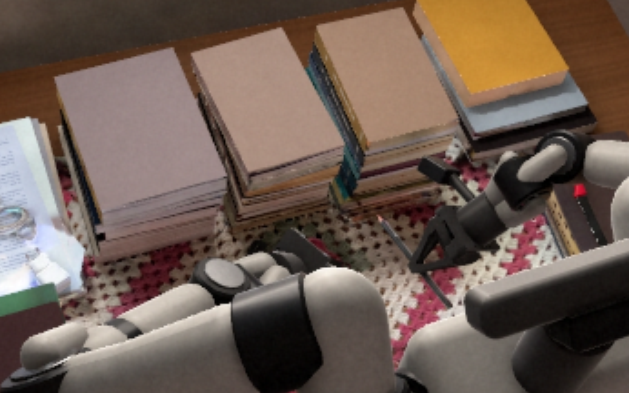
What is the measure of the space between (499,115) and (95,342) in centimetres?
89.0

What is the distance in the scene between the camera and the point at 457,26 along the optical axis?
180.8 cm

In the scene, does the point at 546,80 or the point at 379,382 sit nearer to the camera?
the point at 379,382

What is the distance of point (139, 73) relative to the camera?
159.2cm

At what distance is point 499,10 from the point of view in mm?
1838

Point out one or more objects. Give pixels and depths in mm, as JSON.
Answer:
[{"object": "paperback", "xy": [273, 84], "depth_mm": 1589}, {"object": "yellow book", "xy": [499, 28], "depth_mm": 1816}]

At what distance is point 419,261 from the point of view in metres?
1.515

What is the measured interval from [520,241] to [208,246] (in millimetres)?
456

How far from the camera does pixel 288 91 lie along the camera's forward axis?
1.584m

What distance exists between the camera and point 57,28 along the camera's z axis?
1880mm

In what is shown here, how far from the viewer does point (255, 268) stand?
4.333 feet

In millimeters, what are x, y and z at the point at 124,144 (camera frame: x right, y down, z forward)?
(-253, -69, 1528)

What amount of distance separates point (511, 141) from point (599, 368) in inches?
33.36

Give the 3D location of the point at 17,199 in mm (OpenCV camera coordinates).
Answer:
(-415, 4, 1598)

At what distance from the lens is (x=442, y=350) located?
3.093 ft

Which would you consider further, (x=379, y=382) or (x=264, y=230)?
(x=264, y=230)

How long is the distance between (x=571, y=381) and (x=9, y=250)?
2.961ft
